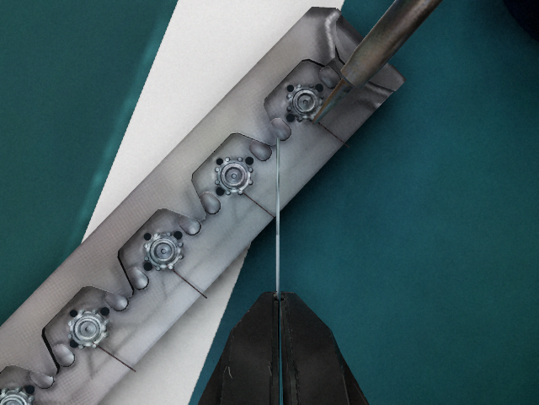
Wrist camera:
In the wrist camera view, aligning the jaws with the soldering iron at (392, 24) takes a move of 2.6 centimetres right and 5.7 centimetres up.
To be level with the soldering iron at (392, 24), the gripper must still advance 3.0 centimetres.
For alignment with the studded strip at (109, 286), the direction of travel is left.
